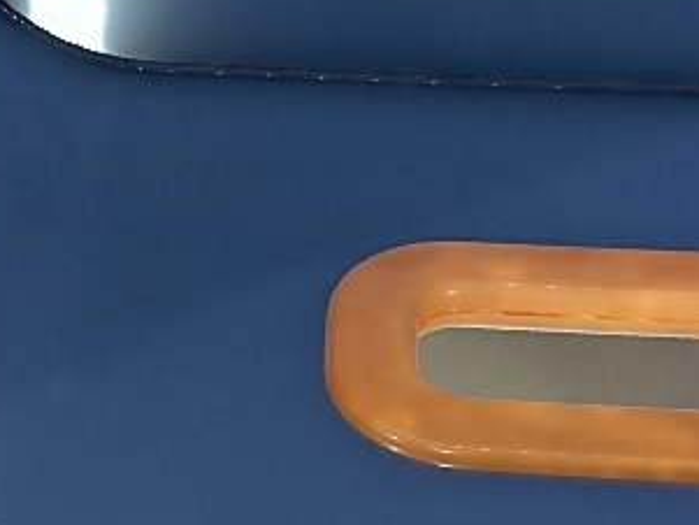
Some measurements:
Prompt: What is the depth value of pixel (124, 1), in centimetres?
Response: 21.1

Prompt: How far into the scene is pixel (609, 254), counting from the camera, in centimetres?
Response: 18.3

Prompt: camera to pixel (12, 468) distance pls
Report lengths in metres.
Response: 0.151

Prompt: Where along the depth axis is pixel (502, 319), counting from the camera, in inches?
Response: 7.0

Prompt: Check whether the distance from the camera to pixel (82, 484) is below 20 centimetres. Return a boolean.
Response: true

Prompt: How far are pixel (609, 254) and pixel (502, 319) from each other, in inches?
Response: 0.5

